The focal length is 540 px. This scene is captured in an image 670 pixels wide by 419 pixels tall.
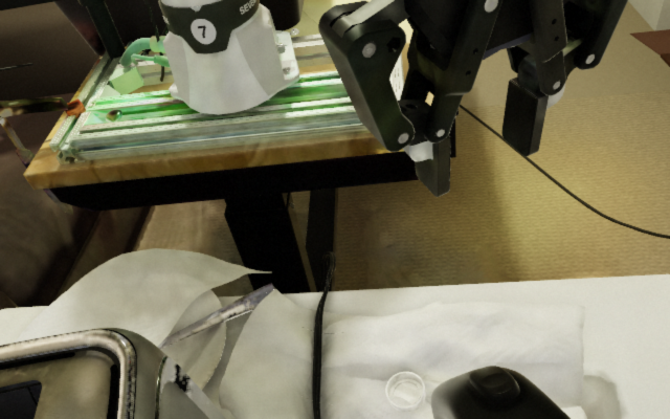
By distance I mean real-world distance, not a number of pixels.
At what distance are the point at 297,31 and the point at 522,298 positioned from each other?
1.843 feet

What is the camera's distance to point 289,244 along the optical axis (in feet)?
2.903

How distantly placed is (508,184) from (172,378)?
5.074 ft

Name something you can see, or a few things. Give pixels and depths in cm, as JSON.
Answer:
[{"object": "black power cord", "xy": [318, 330], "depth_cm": 47.4}, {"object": "clear round lid", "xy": [405, 386], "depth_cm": 42.0}, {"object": "metal utensil", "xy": [236, 309], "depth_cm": 49.7}]

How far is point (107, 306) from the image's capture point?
521mm

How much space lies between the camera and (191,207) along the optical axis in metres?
1.831

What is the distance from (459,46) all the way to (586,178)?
5.379ft

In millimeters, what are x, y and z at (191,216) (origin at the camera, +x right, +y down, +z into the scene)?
(-478, 23, 1799)

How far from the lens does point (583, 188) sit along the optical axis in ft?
5.397

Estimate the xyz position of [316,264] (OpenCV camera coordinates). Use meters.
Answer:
(-0.043, 0.130, 1.278)

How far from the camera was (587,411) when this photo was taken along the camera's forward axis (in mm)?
408

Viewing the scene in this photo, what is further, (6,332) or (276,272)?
(276,272)

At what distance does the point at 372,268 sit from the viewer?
4.998 feet

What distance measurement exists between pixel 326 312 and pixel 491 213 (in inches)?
47.94

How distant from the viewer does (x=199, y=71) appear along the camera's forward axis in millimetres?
695

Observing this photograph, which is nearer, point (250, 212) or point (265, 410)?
point (265, 410)

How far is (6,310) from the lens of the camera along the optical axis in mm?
566

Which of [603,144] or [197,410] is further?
[603,144]
